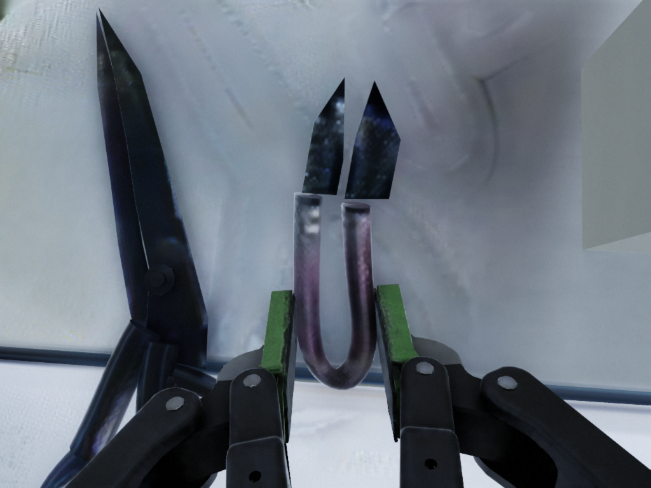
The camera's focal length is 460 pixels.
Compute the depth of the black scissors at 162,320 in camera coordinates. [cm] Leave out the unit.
17.2
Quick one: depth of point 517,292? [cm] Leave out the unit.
17.7
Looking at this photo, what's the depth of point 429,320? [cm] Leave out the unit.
17.7
